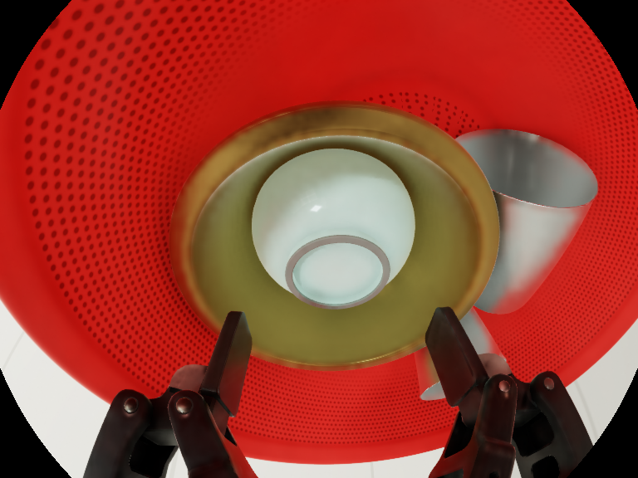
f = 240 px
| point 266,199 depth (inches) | 5.6 |
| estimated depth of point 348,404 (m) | 0.209 |
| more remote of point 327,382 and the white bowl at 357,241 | point 327,382 |
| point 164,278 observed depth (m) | 0.121 |
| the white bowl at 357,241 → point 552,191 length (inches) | 7.0 |
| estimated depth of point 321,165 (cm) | 13.3 |
